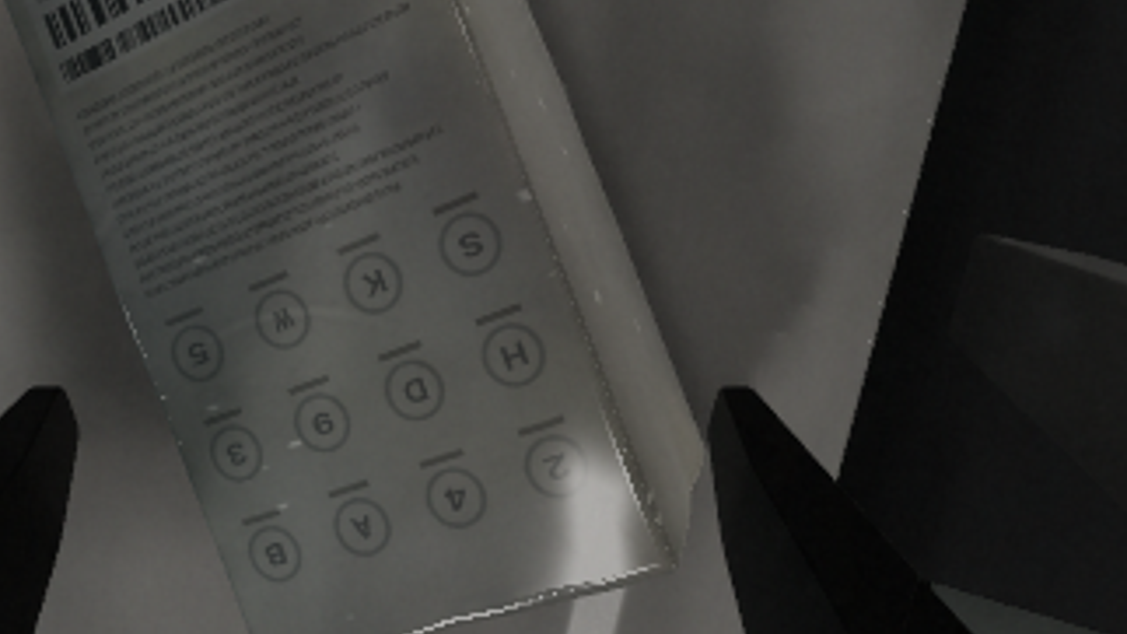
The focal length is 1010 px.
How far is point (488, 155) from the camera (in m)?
0.189
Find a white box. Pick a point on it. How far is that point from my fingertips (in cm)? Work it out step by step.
Where the fingertips would meet: pixel (392, 410), depth: about 13.8 cm
White box: pixel (278, 292), depth: about 20.6 cm
Ahead = object depth - fingertip depth = 20.6 - 13.8 = 6.8 cm
Right of the fingertips: about -2.6 cm
Down from the fingertips: about -1.5 cm
Total distance = sqrt(ahead^2 + right^2 + down^2) = sqrt(6.8^2 + (-2.6)^2 + (-1.5)^2) = 7.4 cm
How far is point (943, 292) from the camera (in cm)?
92.8
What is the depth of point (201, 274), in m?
0.211
